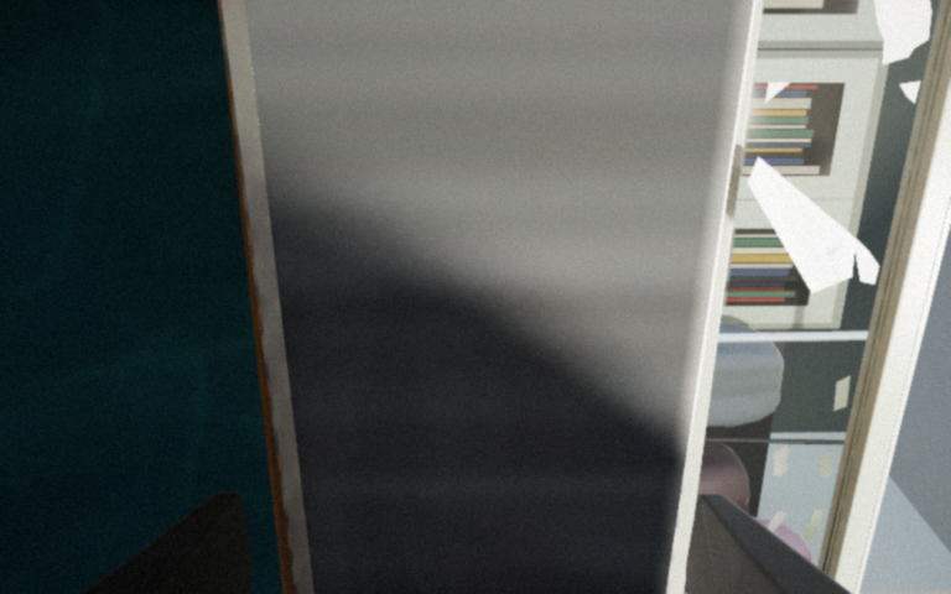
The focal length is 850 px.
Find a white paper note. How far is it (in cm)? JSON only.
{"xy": [902, 16], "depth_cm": 73.5}
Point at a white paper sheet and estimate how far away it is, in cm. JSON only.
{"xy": [809, 228], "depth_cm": 77.4}
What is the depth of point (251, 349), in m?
0.829
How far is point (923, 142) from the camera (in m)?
0.777
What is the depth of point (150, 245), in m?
0.782
